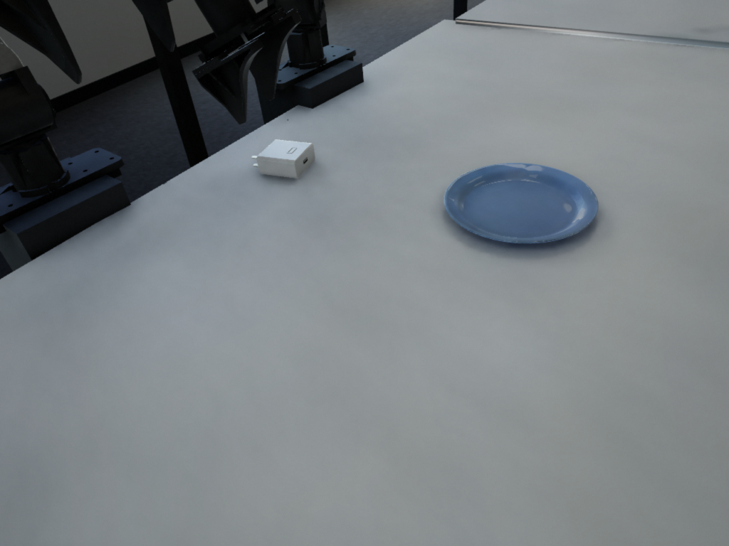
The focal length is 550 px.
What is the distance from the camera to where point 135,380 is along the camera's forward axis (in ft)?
1.64

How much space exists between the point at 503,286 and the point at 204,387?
0.30 m

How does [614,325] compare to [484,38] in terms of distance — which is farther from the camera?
[484,38]

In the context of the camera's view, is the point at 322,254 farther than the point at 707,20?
No

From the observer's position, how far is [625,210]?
642mm

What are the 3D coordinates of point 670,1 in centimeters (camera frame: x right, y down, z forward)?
(67.6, -60.0, 122.5)

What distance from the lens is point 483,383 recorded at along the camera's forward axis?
46.5 cm

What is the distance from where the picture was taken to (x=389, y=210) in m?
0.68

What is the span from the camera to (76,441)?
454 mm

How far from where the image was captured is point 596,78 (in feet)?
3.13

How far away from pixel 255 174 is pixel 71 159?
0.25m

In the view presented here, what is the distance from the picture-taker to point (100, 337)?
0.55 meters

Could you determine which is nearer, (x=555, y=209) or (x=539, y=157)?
(x=555, y=209)

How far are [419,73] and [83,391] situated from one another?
81.1 cm

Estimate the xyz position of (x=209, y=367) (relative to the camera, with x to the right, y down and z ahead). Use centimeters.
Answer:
(-14.1, 8.6, 50.6)

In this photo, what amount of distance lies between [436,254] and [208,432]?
0.30 metres

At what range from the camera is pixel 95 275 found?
24.81 inches
